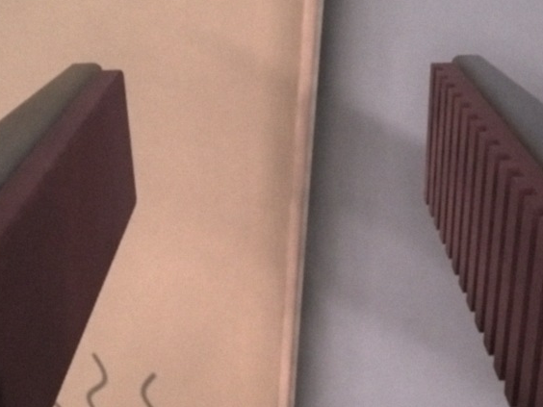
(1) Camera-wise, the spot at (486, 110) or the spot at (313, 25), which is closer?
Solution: the spot at (486, 110)
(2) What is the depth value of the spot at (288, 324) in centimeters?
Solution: 17.2 cm
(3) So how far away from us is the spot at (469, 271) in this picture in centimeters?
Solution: 8.5 cm
